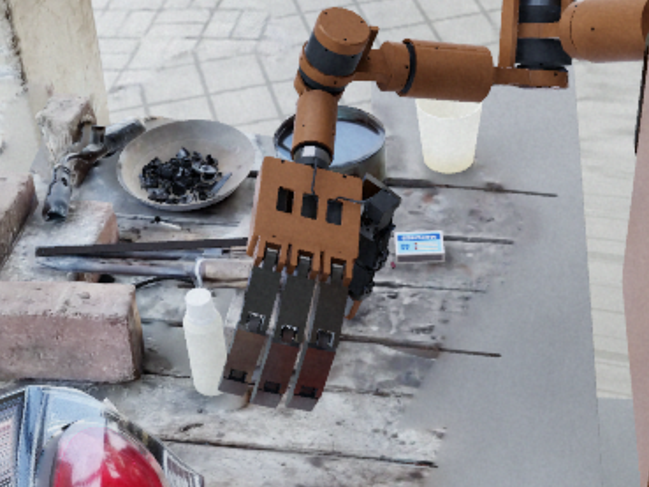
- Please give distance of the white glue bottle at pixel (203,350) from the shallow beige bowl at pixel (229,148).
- 0.50 m
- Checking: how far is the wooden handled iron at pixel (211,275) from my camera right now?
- 1.64 m
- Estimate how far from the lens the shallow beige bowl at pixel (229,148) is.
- 1.99 m
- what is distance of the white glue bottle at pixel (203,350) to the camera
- 1.57 m
